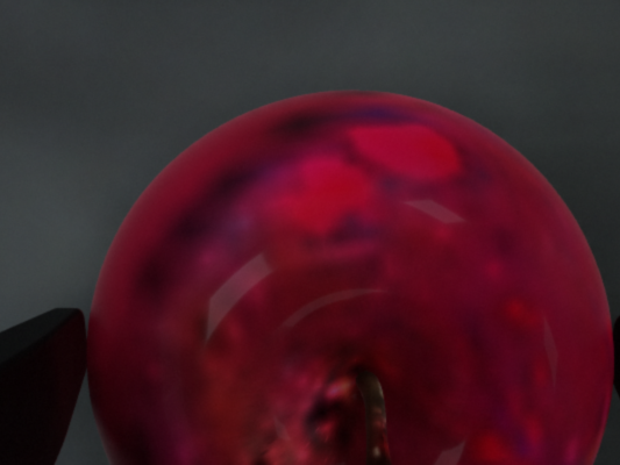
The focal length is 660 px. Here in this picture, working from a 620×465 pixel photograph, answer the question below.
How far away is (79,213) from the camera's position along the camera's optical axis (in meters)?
0.15

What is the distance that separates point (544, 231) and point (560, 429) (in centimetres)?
2.5

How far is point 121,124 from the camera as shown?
0.14 m

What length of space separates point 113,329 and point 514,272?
0.169 feet

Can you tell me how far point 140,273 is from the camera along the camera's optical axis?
8.4 cm

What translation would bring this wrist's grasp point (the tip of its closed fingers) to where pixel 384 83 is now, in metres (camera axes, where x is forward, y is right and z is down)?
(0.038, 0.010, -0.051)

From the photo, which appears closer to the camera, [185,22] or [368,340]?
[368,340]

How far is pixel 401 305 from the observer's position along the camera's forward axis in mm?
81

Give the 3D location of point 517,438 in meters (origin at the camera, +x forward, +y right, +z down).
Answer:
(0.083, 0.026, 0.026)

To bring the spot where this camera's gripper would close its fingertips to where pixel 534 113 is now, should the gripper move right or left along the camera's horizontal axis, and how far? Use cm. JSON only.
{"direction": "right", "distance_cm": 4.4}

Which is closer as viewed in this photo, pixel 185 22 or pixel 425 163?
pixel 425 163

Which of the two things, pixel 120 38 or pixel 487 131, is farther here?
pixel 120 38

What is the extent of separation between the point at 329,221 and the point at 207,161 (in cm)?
2.0

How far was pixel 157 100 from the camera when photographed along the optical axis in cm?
14.5

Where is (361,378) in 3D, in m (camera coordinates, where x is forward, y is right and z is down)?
(0.089, 0.007, 0.020)

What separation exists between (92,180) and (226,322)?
0.08 metres

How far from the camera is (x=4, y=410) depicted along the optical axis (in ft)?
0.26

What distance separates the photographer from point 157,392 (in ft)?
0.27

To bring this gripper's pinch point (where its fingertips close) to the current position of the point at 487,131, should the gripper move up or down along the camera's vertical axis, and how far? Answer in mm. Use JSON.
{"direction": "up", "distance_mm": 33}

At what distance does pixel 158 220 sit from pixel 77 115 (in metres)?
0.07

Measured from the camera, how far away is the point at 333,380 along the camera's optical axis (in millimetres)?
89

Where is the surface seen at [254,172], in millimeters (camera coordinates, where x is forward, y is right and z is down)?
(83, -7, -8)

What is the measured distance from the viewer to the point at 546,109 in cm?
15.0

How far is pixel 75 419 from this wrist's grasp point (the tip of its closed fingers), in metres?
0.08

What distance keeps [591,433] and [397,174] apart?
43 mm
